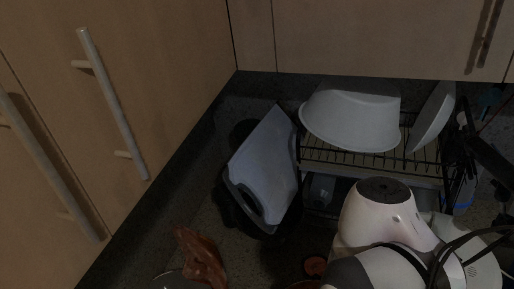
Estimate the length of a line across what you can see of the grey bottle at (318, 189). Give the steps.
Physical size ≈ 6.6 cm
Edge pixels: (310, 188), (332, 193)
Size in pixels = sqrt((332 - 310)^2 + (193 - 188)^2) = 23 px
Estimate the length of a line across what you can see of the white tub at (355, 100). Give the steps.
Physical size ≈ 27.1 cm
Edge pixels: (298, 111), (399, 116)
Size in pixels = sqrt((399 - 298)^2 + (116 - 111)^2) = 101 px
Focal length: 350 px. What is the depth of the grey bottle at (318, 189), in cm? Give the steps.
Distance = focal length * physical size / size in pixels = 350 * 6.6 / 23 = 100.4 cm
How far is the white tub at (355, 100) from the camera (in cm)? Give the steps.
Distance = focal length * physical size / size in pixels = 350 * 27.1 / 101 = 93.9 cm
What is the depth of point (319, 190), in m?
1.03
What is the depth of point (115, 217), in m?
0.46
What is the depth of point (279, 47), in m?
0.73
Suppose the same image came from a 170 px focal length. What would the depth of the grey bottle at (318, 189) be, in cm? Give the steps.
Distance = focal length * physical size / size in pixels = 170 * 6.6 / 23 = 48.8 cm
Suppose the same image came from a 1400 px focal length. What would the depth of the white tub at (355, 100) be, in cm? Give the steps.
Distance = focal length * physical size / size in pixels = 1400 * 27.1 / 101 = 375.6 cm
